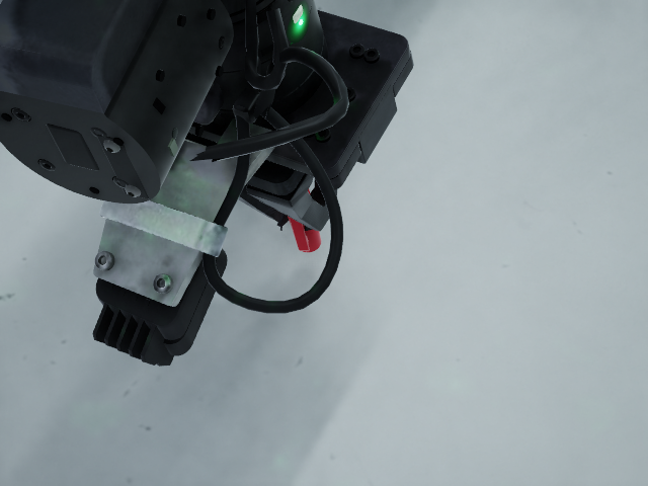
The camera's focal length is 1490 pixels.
The spot at pixel [108, 144] closer than the spot at pixel [461, 484]?
Answer: yes
How much distance separates the camera from the spot at pixel [71, 238]?
Answer: 693 mm
In this picture, how far from the camera is the spot at pixel [55, 172]?
Answer: 463 mm
Checking: how far is the spot at pixel [565, 169] from my camera right now?
Answer: 671 mm
What's the z-distance of the spot at pixel [485, 24] from the camera?
Answer: 722 mm
Can you tell how far the spot at pixel [319, 328] is from the camera?
Answer: 647 mm
Distance of the spot at pixel [485, 24] relative to the spot at pixel [55, 172]?
Answer: 316 mm
